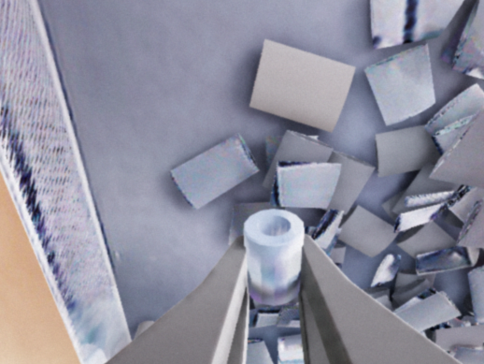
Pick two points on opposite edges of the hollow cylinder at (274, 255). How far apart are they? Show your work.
True span ≈ 2.6 cm
Endpoints: (274, 208), (274, 305)
Apparent span = 305 - 208 = 97 px
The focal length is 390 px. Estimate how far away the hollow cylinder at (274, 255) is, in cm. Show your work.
Distance = focal length * true span / apparent span = 390 * 2.6 / 97 = 10.5 cm
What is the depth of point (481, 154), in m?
0.142
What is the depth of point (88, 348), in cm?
18.9
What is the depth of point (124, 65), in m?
0.137
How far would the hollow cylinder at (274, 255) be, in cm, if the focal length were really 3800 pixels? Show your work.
Distance = focal length * true span / apparent span = 3800 * 2.6 / 97 = 101.9 cm
